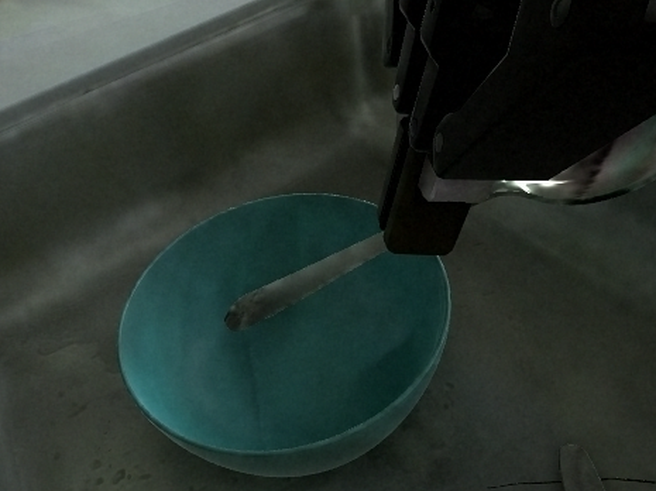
- What is the true 3D distance from the surface at (374, 275) to the surface at (96, 325)?
- 20.4 cm
- Compare the surface at (374, 275) with the surface at (48, 298): which one is closer to the camera?
- The surface at (374, 275)
- From this vantage point, how far off is the surface at (436, 385)?
- 32.1 cm
- Which sits further from the lens, the surface at (383, 422) or the surface at (199, 247)?
- The surface at (199, 247)
- Where along the depth axis is the surface at (380, 319), counting from the camera?
- 34.0 cm
- Give me the range from the camera to the surface at (96, 325).
- 38.7 cm
- What is the distance between the surface at (436, 385) and the surface at (199, 247), measured point to point?
- 16.2 cm
